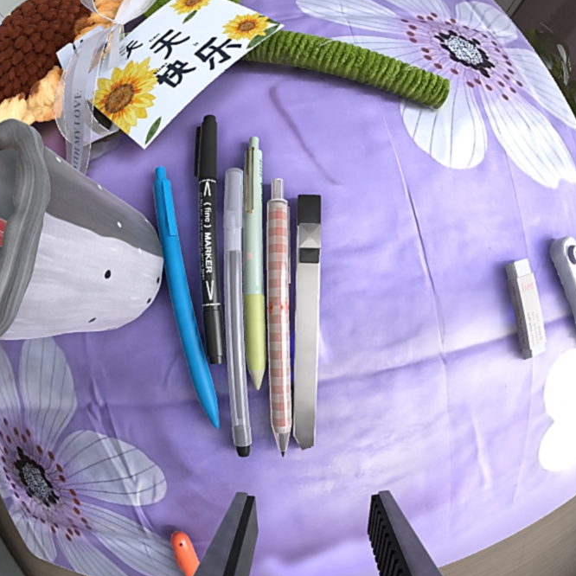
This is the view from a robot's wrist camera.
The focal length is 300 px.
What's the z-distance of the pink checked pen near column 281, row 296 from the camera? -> 0.141 metres
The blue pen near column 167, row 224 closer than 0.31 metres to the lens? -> yes
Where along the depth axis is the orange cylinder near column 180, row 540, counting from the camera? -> 0.128 metres
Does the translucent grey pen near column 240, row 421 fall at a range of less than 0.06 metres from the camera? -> no
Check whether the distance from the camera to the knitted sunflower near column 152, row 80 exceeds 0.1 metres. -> yes
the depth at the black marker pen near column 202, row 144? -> 0.149 metres
